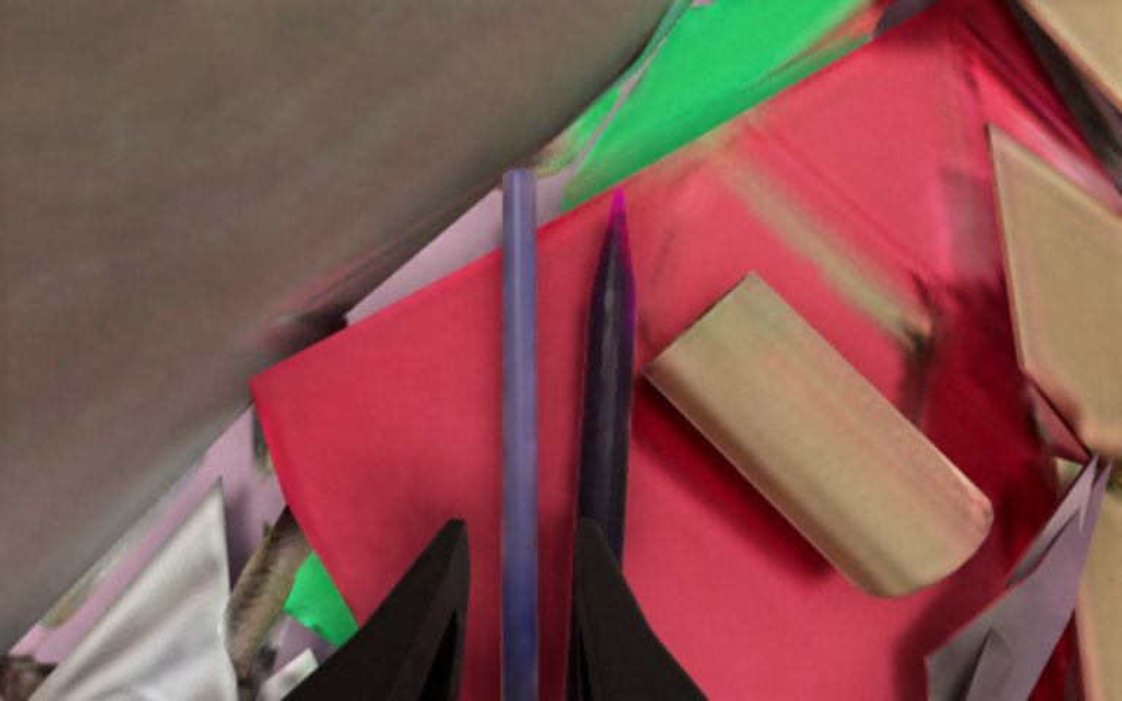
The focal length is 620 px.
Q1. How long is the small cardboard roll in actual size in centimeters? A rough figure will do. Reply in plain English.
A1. I'd guess 7 centimeters.

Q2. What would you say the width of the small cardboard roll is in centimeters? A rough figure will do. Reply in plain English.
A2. Around 3 centimeters across.

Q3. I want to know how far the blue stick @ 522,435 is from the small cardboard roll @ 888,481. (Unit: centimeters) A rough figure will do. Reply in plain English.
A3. Straight line: 7 centimeters.

